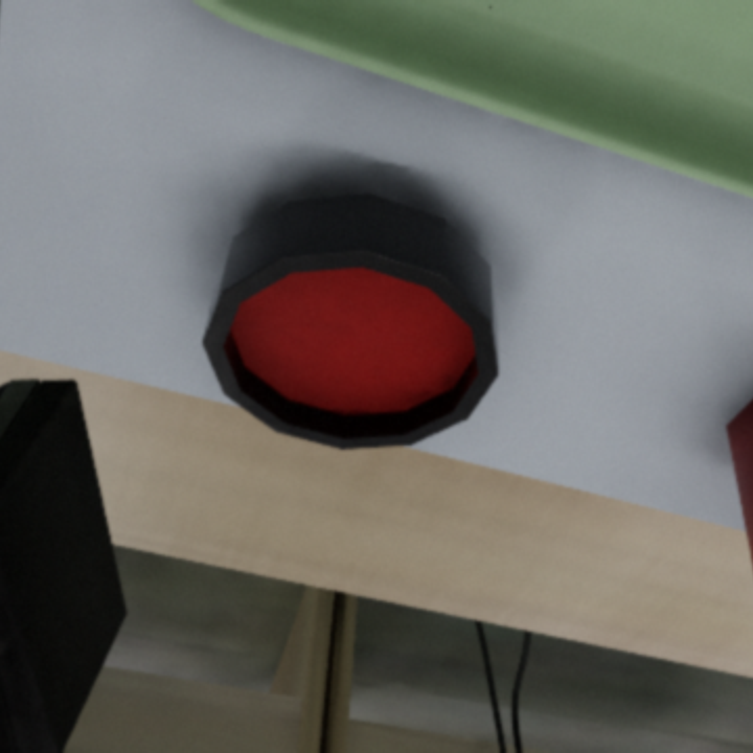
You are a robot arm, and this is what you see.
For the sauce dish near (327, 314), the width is 4.9 cm.
